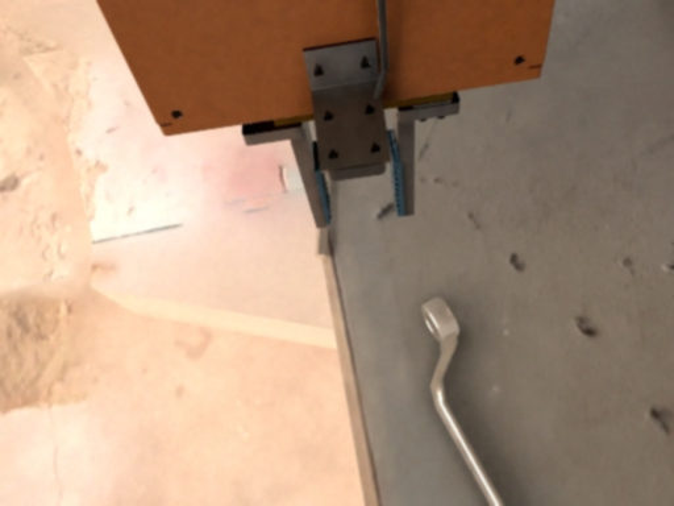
dist pixel (129,41) to the silver offset ring spanner at (436,311) (centimetres)? A rough figure will do. -> I'd say 21 cm.
How far from pixel (499,58) is pixel (237,32) (centimetres)? A rough figure will do. -> Looks like 10 cm.
How far into the scene is pixel (499,58), counting from the camera (centimetres)? A rough figure will do. -> About 22 cm.
Who's farther from the camera here, the silver offset ring spanner at (436,311) or pixel (129,41)? -> The silver offset ring spanner at (436,311), I'd say.
How far is pixel (237,32) from me, looking through this camera (centimetres)? A rough figure will do. -> I'd say 21 cm.
